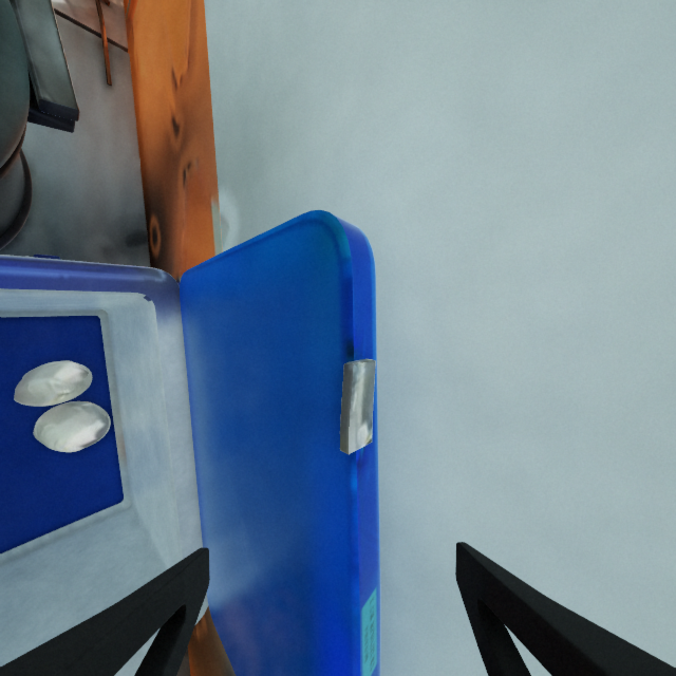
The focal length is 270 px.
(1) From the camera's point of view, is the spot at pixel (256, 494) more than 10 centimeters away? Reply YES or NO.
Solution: YES.
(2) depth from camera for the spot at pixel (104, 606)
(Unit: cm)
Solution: 38.1 centimeters.
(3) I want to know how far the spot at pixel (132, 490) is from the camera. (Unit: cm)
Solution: 56.0 centimeters.
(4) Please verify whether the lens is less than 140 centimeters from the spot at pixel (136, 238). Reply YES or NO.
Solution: YES.
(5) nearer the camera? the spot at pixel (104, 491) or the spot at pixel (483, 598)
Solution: The spot at pixel (483, 598).
